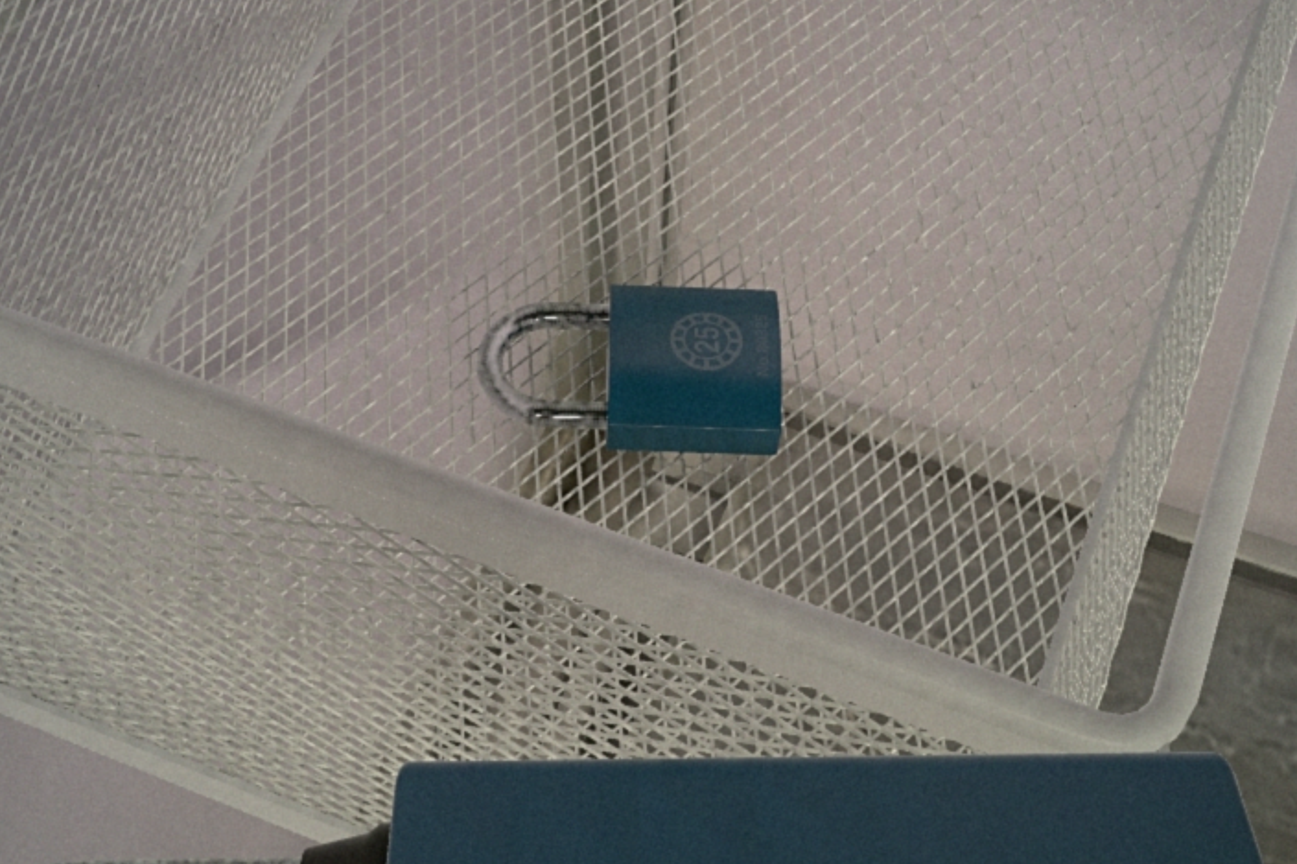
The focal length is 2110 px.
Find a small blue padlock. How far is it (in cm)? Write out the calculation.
Position in the image: (658, 393)
Edges: (475, 362), (780, 373)
Apparent size = √((780 − 475)² + (373 − 362)²) = 305 px
Actual size ≈ 4.3 cm
Depth = focal length × actual size ÷ apparent size = 2110 × 4.3 ÷ 305 = 29.7 cm
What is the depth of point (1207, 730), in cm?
58.8
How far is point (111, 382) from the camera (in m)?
0.188
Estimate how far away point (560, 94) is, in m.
0.563
